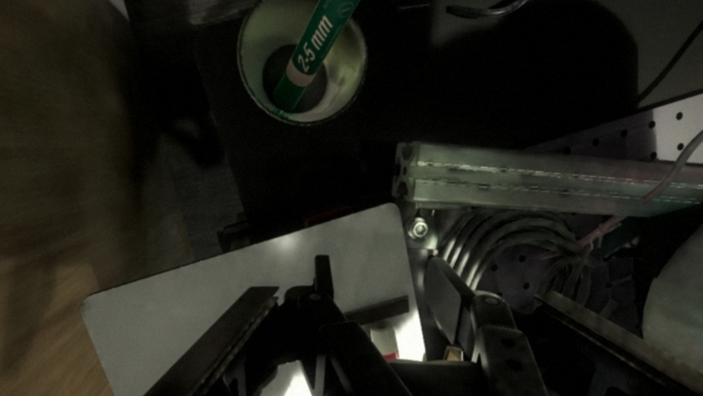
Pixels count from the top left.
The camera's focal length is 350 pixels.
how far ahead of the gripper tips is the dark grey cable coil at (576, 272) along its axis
0.086 metres
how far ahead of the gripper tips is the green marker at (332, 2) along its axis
0.037 metres
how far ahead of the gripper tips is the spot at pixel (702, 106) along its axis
0.144 metres
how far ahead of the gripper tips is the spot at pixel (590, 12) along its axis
0.149 metres
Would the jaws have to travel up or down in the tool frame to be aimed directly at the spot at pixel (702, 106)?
up
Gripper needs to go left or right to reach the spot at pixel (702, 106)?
right
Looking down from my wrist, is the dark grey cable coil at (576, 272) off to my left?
no
